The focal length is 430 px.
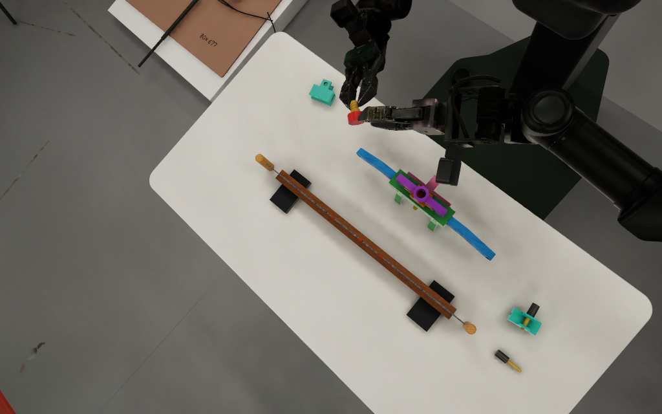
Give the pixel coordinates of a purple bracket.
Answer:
(430, 202)

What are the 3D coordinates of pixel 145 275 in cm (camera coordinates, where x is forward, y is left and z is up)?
(208.9, 90.6, -33.6)

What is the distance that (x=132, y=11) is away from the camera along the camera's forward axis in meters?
2.287

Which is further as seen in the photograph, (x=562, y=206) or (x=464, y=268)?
(x=562, y=206)

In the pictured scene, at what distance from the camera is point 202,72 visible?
2.118 m

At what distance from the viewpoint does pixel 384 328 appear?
103.5 centimetres

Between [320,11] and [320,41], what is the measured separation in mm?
160

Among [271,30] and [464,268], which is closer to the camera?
[464,268]

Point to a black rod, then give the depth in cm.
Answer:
(170, 28), 216.0 cm

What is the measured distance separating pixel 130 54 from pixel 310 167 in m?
1.749

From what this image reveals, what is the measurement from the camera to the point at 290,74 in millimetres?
1227

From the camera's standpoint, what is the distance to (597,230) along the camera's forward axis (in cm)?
169.0

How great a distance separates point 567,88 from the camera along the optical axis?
1.505 m

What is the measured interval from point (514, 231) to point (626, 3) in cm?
51.7

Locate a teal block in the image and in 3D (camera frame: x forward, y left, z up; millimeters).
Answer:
[532,329], at (937, -440, -268)

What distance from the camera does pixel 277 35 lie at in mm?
1263

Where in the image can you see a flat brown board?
(210, 29)

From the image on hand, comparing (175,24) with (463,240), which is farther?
(175,24)

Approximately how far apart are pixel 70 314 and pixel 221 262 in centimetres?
84.5

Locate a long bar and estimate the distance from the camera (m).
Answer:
[295,189], 1.124 m

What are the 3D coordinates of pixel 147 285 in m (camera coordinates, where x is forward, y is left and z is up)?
(2.077, 0.888, -0.381)

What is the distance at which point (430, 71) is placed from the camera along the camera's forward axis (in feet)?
6.430
